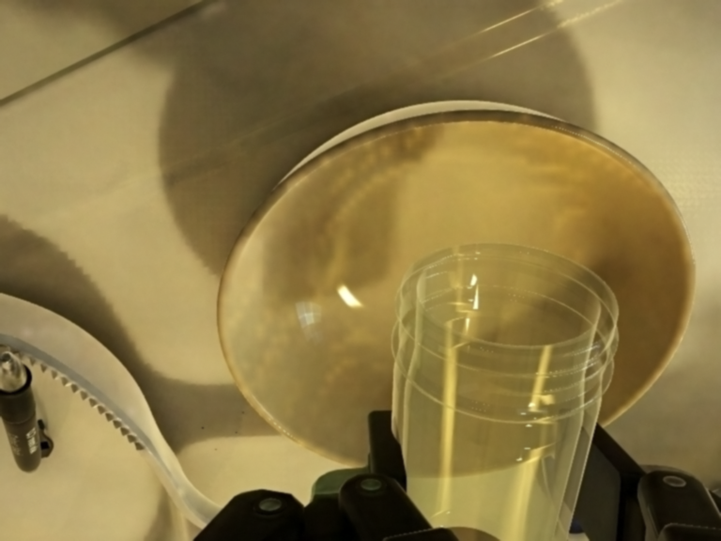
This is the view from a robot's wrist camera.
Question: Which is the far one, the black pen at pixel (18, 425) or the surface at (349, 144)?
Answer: The black pen at pixel (18, 425).

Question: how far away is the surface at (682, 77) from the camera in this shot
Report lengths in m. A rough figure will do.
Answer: About 0.20 metres.

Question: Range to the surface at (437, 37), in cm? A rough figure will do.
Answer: About 19 centimetres.

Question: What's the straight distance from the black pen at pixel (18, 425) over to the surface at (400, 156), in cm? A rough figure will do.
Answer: About 16 centimetres.

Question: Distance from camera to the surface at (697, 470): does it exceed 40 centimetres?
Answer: Nope.

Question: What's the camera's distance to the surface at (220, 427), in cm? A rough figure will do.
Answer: About 30 centimetres.

